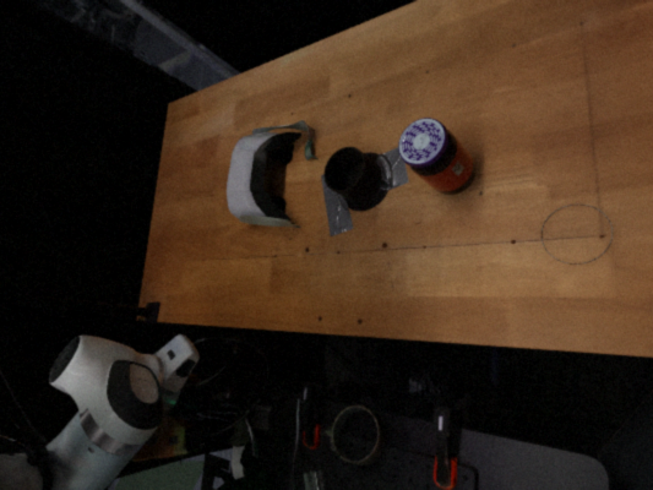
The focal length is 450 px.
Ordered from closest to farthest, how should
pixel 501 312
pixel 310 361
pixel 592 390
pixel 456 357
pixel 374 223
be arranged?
pixel 501 312 → pixel 374 223 → pixel 592 390 → pixel 456 357 → pixel 310 361

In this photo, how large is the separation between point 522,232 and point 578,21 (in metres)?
0.307

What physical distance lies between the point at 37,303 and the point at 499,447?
33.17 inches

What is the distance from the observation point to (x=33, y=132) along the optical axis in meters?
0.968

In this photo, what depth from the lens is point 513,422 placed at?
1.272 m

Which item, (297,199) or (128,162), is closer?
(297,199)

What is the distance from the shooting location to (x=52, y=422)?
3.077 feet

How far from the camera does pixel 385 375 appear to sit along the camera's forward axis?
153.6 centimetres

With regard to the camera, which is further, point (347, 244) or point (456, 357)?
point (456, 357)

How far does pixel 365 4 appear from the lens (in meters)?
1.130

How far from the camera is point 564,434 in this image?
1203 mm

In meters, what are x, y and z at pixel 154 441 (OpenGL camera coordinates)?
(-0.261, -0.299, -0.666)

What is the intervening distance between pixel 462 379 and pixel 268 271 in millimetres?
893

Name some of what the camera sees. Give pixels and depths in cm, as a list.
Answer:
- vr headset (249, 185): 84.6 cm
- black round holder (384, 173): 76.2 cm

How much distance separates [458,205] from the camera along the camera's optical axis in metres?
0.686

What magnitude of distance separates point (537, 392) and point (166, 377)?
1117 millimetres

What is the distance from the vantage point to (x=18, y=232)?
93.0 centimetres

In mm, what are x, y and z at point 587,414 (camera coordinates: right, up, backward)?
(715, -466, -1265)
